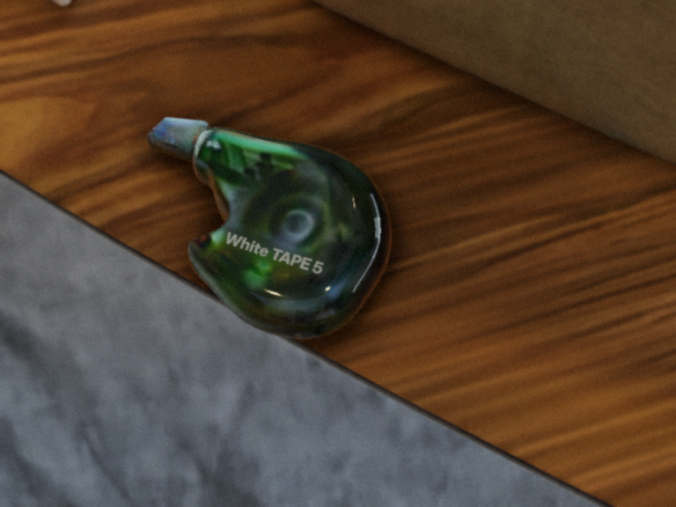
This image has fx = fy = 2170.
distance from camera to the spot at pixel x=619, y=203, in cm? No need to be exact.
About 60 cm
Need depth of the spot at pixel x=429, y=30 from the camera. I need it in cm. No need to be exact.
About 61 cm
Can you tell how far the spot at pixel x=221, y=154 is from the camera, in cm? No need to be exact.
About 59 cm
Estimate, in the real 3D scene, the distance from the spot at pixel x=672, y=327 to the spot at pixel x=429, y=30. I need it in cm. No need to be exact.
About 11 cm
